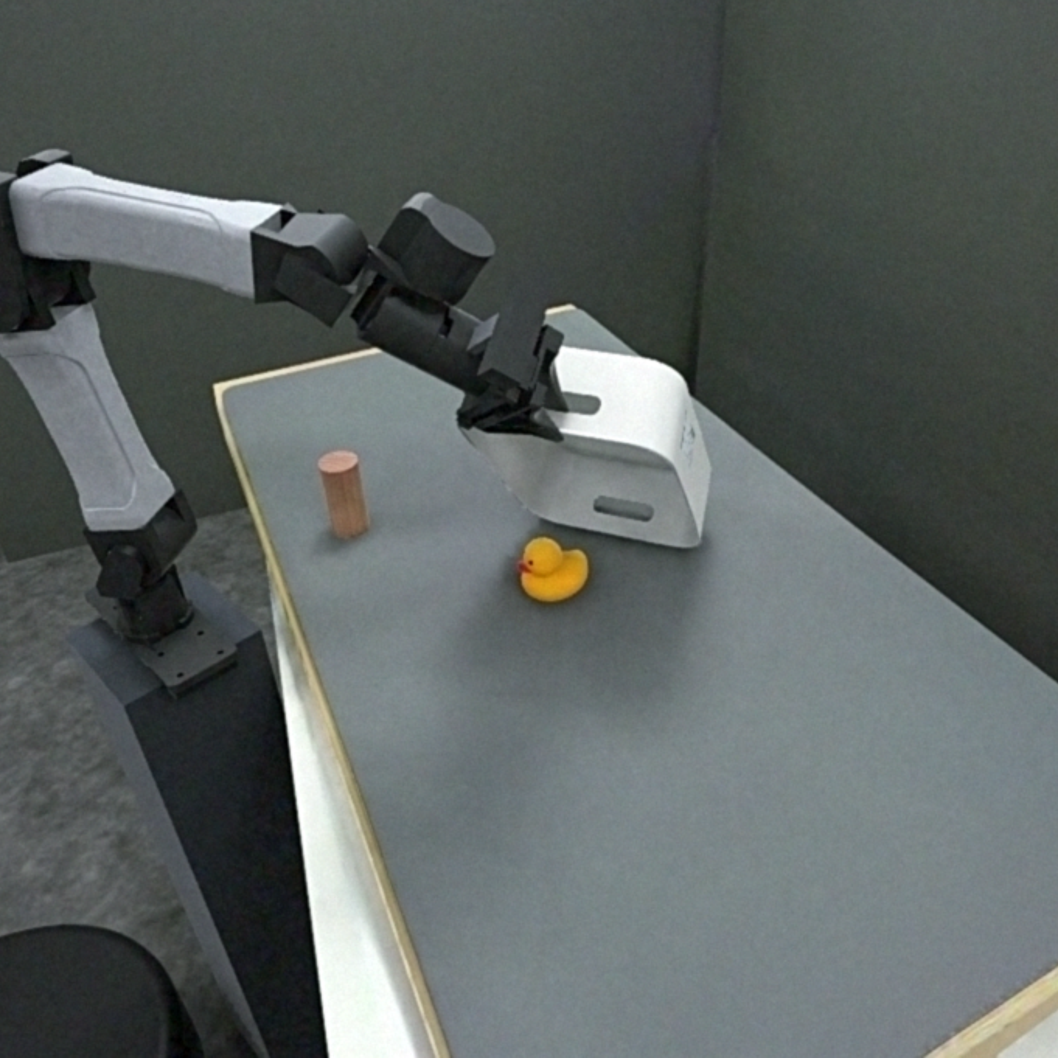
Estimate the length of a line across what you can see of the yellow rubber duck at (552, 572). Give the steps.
Real span ≈ 6.8 cm
Edge pixels: (522, 560), (582, 584)
Apparent span = √((582 - 522)² + (584 - 560)²) = 65 px
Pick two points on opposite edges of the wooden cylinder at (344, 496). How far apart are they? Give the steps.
Real span ≈ 10.1 cm
Edge pixels: (336, 452), (352, 537)
Apparent span = √((352 - 336)² + (537 - 452)²) = 86 px
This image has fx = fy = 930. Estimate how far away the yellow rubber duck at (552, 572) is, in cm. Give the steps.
Distance from the camera = focal length × real span / apparent span = 930 × 6.8 / 65 = 97.3 cm
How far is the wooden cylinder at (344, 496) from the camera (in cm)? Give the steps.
Distance from the camera = focal length × real span / apparent span = 930 × 10.1 / 86 = 109.2 cm
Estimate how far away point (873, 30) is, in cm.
180.9
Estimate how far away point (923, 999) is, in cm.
63.4
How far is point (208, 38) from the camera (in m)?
1.903
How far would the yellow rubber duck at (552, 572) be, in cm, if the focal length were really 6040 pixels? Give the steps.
Distance from the camera = focal length × real span / apparent span = 6040 × 6.8 / 65 = 631.9 cm
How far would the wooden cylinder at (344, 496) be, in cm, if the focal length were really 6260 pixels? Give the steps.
Distance from the camera = focal length × real span / apparent span = 6260 × 10.1 / 86 = 735.2 cm
